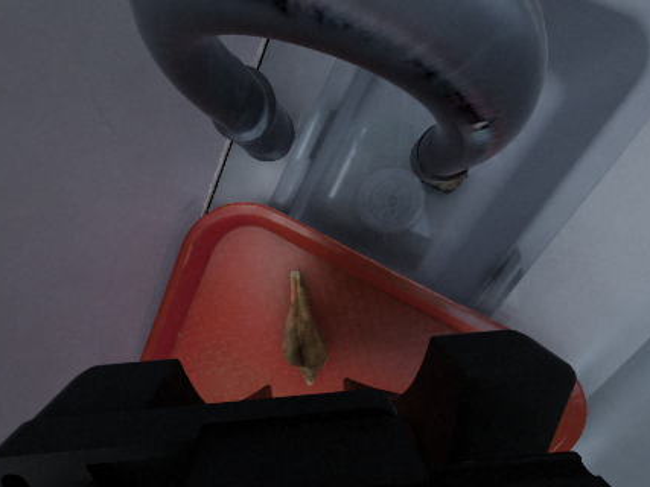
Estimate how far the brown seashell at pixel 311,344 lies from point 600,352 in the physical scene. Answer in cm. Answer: My estimate is 19.7 centimeters.
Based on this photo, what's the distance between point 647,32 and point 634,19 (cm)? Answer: I'd say 1.1 centimeters.
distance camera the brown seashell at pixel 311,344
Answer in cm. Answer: Estimated at 15.9 centimeters.
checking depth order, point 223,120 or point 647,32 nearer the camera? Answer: Point 223,120, I think.
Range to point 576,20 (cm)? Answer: Somewhere near 16.1 centimeters.
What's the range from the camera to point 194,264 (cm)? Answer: 17.1 centimeters, roughly.
